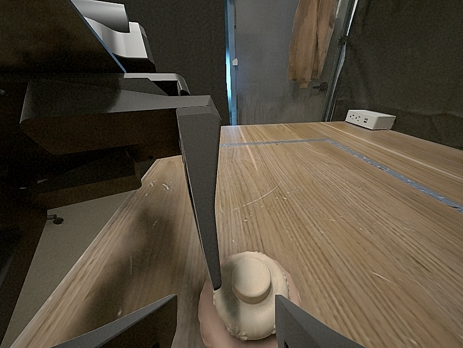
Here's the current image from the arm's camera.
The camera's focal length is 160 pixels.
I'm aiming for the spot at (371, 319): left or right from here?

right

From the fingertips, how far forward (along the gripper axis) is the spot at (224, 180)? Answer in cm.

21.9

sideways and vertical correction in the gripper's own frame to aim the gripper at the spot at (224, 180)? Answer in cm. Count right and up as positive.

-2.4, 5.8

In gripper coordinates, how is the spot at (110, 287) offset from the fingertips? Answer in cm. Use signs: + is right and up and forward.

-10.7, -3.7, 7.4

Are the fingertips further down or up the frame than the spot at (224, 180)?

down

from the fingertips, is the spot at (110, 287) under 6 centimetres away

no

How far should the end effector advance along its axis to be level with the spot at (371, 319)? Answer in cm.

5.4

